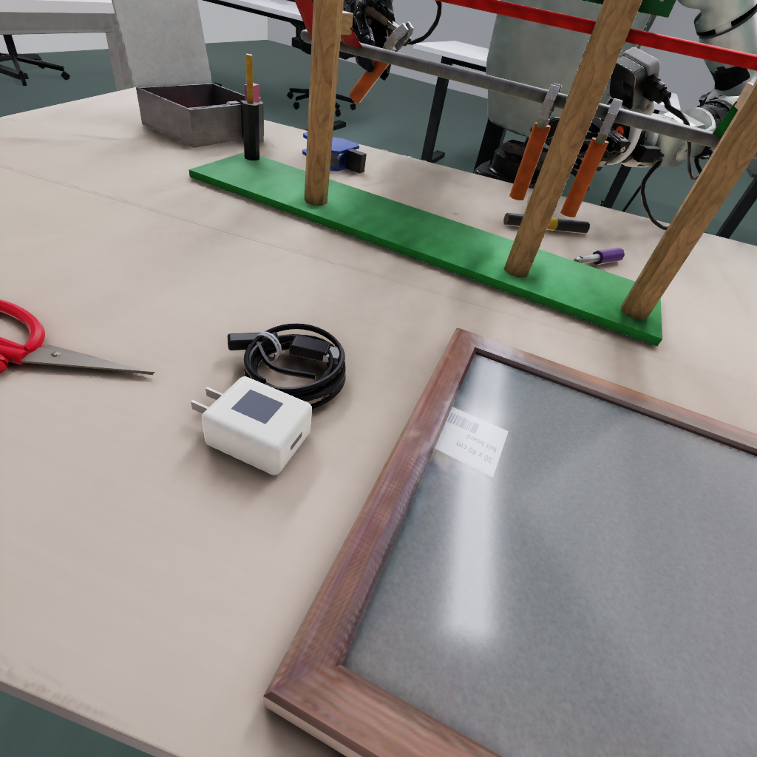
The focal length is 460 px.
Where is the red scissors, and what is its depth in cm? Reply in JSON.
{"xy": [26, 352], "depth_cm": 27.9}
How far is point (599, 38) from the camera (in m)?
0.327
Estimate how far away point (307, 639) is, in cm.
17.8
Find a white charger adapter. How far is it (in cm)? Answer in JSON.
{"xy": [276, 418], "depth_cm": 24.6}
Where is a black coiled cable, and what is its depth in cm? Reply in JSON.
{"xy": [250, 342], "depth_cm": 30.4}
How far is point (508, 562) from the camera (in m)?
0.220
